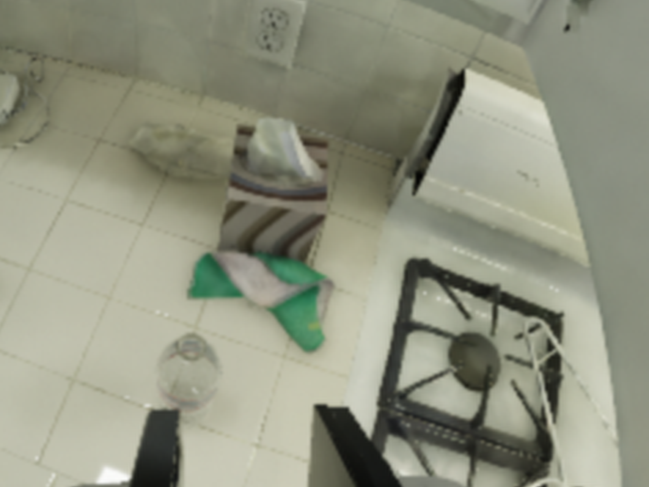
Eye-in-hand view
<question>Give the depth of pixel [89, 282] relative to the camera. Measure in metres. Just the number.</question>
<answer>0.671</answer>
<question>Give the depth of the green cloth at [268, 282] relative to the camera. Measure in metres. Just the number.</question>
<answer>0.705</answer>
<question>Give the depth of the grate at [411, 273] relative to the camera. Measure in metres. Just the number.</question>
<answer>0.802</answer>
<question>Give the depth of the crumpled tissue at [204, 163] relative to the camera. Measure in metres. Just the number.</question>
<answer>0.789</answer>
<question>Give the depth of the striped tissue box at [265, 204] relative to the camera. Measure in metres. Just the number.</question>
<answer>0.635</answer>
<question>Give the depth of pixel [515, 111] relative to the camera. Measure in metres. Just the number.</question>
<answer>0.637</answer>
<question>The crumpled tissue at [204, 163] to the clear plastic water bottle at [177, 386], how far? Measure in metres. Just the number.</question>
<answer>0.385</answer>
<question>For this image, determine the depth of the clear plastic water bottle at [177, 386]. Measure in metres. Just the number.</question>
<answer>0.486</answer>
